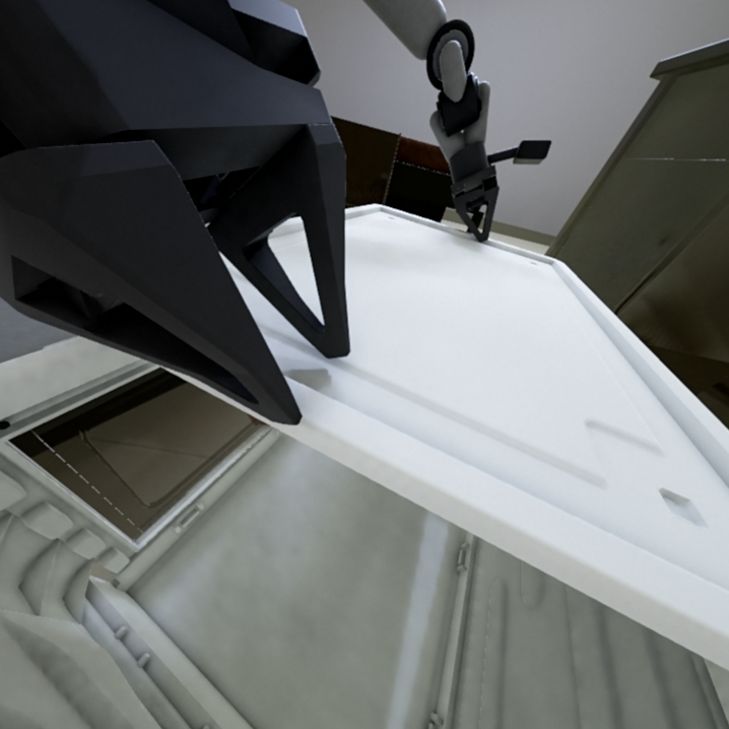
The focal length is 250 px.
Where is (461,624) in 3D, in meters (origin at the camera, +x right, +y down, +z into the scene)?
(0.112, 0.304, 0.306)

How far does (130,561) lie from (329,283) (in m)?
0.38

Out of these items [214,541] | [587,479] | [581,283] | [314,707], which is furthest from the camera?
[581,283]

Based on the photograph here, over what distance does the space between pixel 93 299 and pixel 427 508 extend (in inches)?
4.50

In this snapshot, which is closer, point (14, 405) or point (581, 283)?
point (14, 405)

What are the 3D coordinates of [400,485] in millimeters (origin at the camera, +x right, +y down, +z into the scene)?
(12, 40, 86)

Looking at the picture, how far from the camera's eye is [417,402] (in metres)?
0.12

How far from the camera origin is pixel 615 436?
134mm

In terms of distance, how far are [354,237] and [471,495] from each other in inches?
12.01

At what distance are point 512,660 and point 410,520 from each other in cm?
18.6

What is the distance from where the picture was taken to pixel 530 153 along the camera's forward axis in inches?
14.92

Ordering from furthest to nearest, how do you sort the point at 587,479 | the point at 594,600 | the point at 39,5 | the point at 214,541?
the point at 214,541, the point at 594,600, the point at 587,479, the point at 39,5

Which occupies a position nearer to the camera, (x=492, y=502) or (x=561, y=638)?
(x=492, y=502)

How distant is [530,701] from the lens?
0.19 meters

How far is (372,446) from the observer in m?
0.09

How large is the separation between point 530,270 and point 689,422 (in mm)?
288

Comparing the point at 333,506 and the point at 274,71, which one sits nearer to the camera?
the point at 274,71

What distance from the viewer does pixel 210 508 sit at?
1.141 feet

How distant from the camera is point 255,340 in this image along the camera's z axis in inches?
2.44

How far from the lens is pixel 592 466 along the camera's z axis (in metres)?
0.11

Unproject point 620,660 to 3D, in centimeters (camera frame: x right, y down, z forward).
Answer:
(14.9, 17.3, 15.6)

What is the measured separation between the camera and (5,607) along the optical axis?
0.15m

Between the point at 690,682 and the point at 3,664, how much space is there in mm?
319
